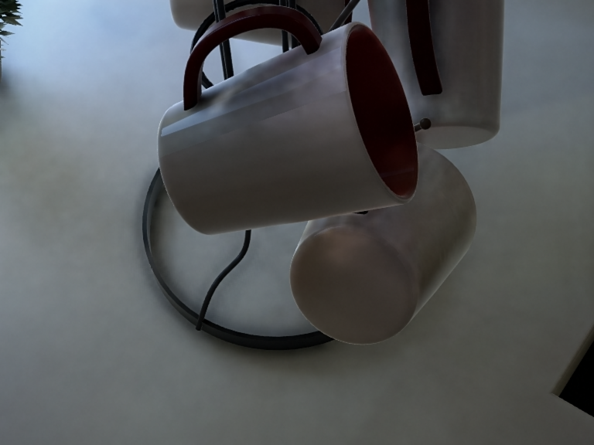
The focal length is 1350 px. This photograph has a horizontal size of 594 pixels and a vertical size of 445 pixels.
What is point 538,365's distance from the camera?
86.0cm

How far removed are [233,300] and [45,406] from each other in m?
0.140

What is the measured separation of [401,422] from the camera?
2.777ft

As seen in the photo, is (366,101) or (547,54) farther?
(547,54)

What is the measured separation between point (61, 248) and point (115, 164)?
75mm

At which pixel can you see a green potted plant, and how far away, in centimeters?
(5, 11), 94.7 centimeters

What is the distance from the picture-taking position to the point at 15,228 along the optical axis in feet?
3.081

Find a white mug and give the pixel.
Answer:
[357, 151]

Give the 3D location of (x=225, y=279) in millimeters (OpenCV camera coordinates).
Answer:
(-48, 38, 907)

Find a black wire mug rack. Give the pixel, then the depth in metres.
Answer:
[224,334], 0.873 metres

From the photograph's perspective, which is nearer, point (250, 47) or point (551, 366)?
point (551, 366)

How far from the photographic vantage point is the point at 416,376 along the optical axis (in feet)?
2.827

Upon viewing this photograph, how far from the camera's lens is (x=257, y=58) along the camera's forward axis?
3.281ft

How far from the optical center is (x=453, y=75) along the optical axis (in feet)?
2.574

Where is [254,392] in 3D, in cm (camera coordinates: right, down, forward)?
(-2.7, 10.9, 86.4)

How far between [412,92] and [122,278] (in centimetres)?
25.0

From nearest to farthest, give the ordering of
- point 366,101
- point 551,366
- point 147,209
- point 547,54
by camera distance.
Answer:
point 366,101 < point 551,366 < point 147,209 < point 547,54

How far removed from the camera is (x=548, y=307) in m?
0.880

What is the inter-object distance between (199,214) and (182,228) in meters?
0.282

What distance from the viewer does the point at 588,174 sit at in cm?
93.0
